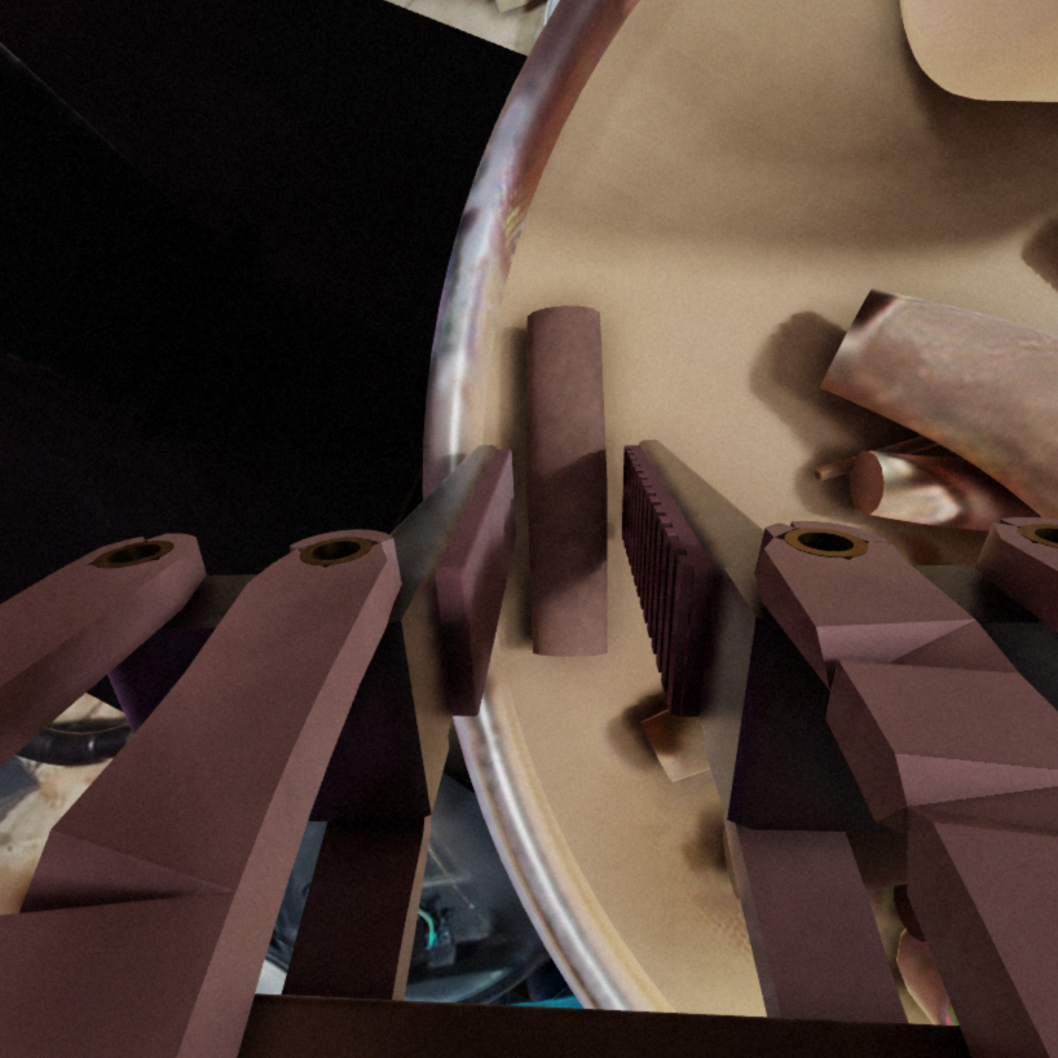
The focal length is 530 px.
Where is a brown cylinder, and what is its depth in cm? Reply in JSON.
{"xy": [578, 558], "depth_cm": 11.1}
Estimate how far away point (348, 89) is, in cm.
39.9
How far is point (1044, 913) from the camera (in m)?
0.02
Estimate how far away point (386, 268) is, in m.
0.39
